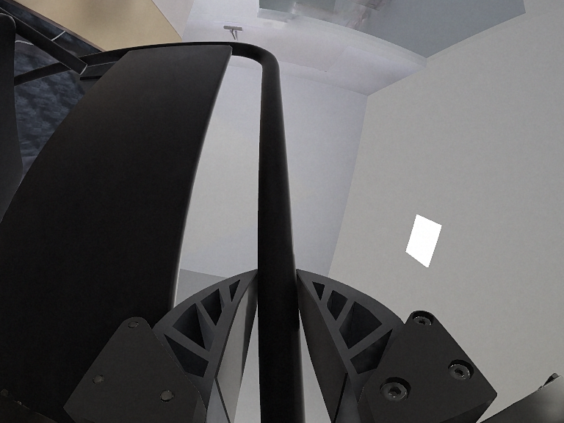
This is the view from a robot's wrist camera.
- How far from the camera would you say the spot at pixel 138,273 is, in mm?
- 94 mm
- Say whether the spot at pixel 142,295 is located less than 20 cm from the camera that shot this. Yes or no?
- Yes
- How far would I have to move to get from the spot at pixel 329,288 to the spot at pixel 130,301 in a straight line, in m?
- 0.078 m
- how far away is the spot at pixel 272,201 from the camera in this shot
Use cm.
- 12.1 cm
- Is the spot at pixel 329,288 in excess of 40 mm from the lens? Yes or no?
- Yes
